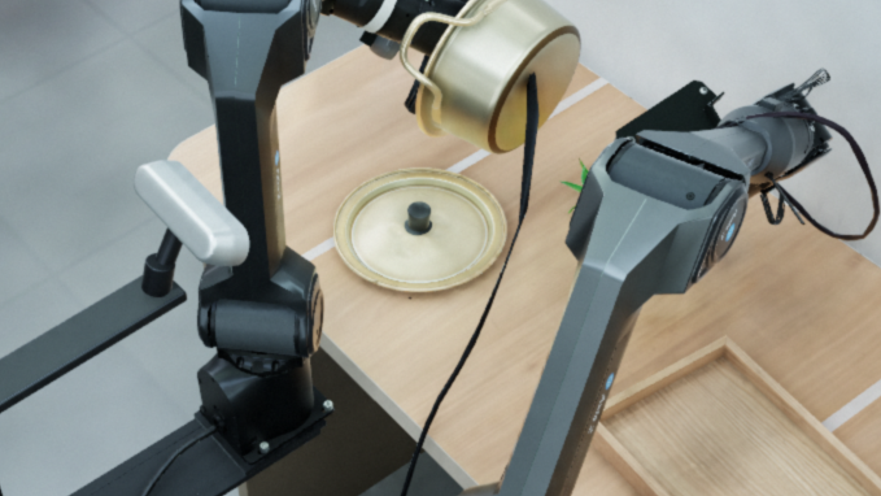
what depth is the gold pot lid at
Answer: 150cm
Width of the gold pot lid please.
Answer: 17cm
What distance separates the wooden tray from the camera?
Answer: 129cm
